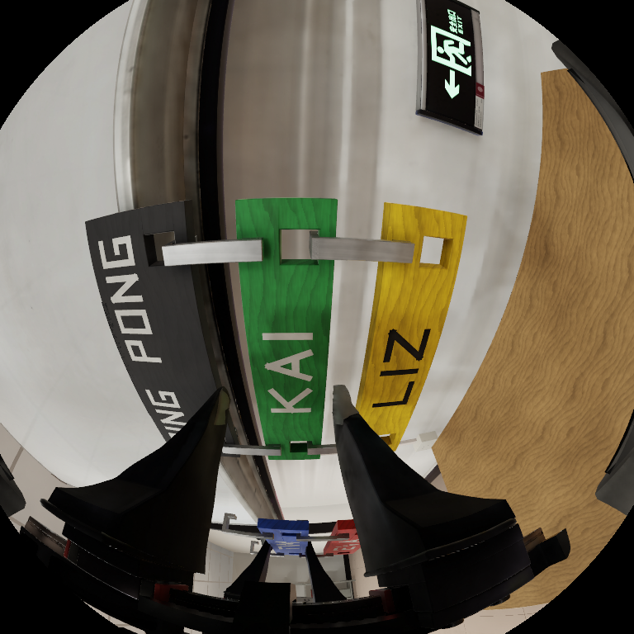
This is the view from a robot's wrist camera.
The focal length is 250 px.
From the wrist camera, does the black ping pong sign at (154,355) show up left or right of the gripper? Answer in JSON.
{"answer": "left"}

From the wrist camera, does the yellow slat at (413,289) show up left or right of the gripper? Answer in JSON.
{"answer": "right"}

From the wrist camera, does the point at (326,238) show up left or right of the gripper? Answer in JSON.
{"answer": "right"}

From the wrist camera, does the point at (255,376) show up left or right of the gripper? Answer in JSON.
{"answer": "left"}

